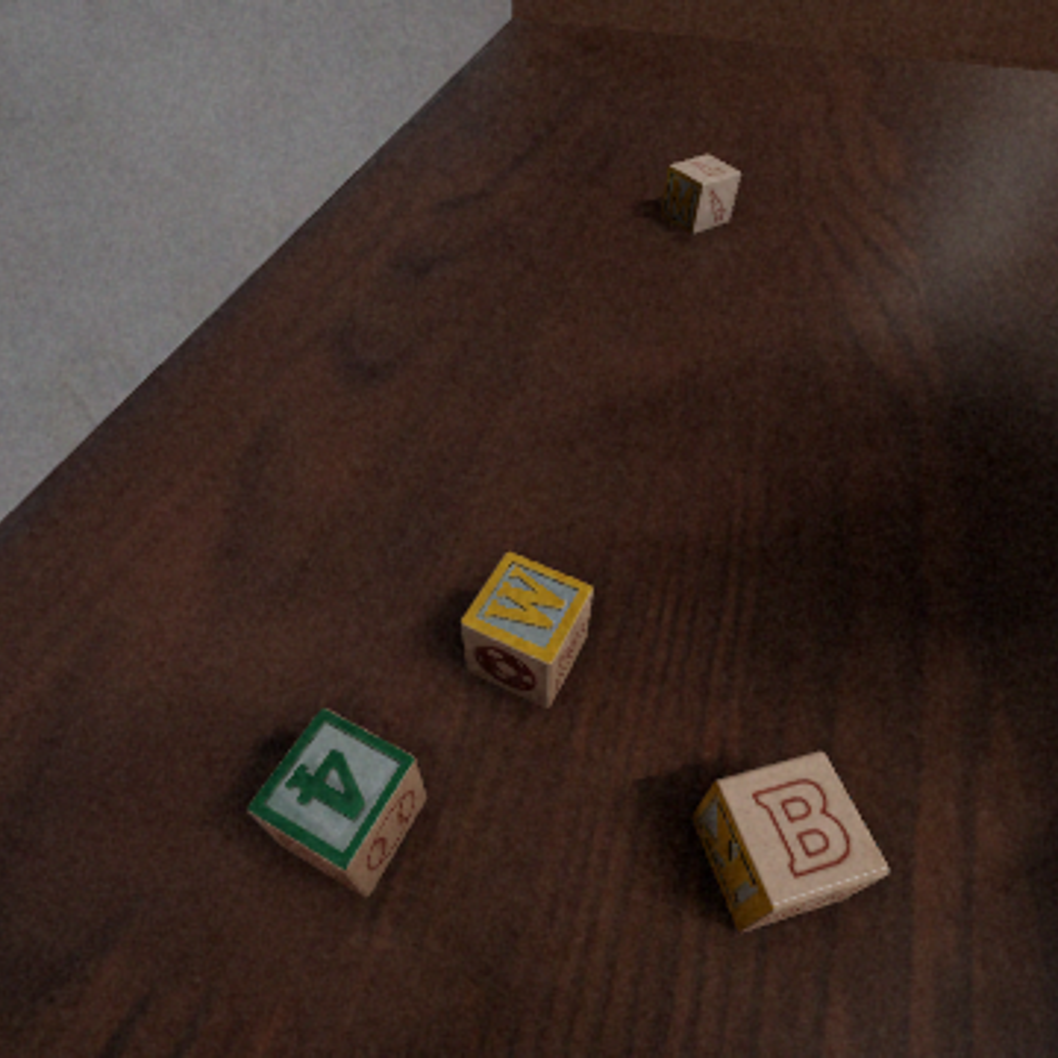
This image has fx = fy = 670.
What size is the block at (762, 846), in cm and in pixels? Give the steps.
Real span ≈ 4.0 cm
Endpoints: (711, 868), (854, 809)
Span in pixels = sqrt((854 - 711)^2 + (868 - 809)^2) = 155 px
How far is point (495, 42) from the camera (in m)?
0.622
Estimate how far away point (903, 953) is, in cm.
16.7
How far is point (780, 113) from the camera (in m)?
0.517
